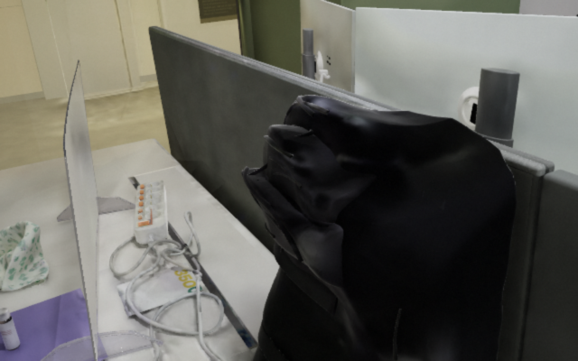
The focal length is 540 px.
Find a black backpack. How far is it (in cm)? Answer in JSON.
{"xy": [414, 286], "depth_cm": 55.0}
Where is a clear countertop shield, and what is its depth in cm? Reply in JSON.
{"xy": [122, 340], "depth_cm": 92.8}
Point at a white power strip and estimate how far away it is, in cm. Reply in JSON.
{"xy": [152, 203], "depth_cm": 142.1}
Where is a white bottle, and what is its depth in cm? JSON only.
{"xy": [6, 328], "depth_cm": 94.3}
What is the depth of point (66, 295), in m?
1.111
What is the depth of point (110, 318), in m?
1.037
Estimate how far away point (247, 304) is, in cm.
104.8
